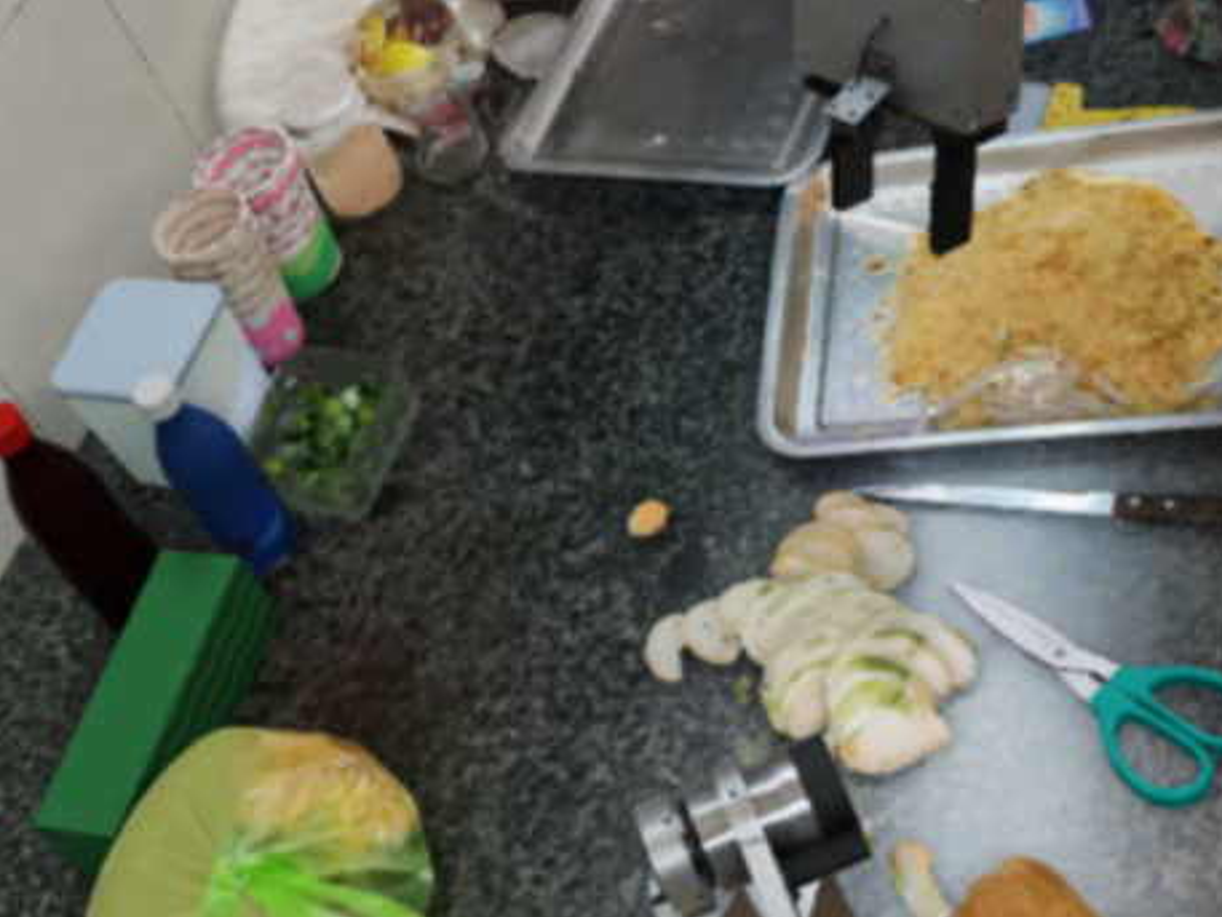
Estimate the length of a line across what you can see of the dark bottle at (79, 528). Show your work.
Actual size: about 6.6 cm
Edges: (48, 556), (119, 495)
Size in pixels = sqrt((119 - 48)^2 + (556 - 495)^2) = 94 px
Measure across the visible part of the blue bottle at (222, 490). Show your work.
Actual size: about 6.1 cm
Edges: (192, 514), (259, 462)
Size in pixels = sqrt((259 - 192)^2 + (514 - 462)^2) = 85 px
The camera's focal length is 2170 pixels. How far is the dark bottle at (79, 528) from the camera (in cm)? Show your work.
Distance = focal length * actual size / size in pixels = 2170 * 6.6 / 94 = 152.4 cm
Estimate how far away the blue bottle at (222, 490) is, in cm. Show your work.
Distance = focal length * actual size / size in pixels = 2170 * 6.1 / 85 = 155.7 cm
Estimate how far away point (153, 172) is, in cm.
183.8
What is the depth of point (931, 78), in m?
1.243
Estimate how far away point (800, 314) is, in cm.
160.2
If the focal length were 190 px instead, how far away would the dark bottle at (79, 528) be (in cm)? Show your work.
Distance = focal length * actual size / size in pixels = 190 * 6.6 / 94 = 13.3 cm
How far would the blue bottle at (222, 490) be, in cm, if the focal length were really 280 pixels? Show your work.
Distance = focal length * actual size / size in pixels = 280 * 6.1 / 85 = 20.1 cm
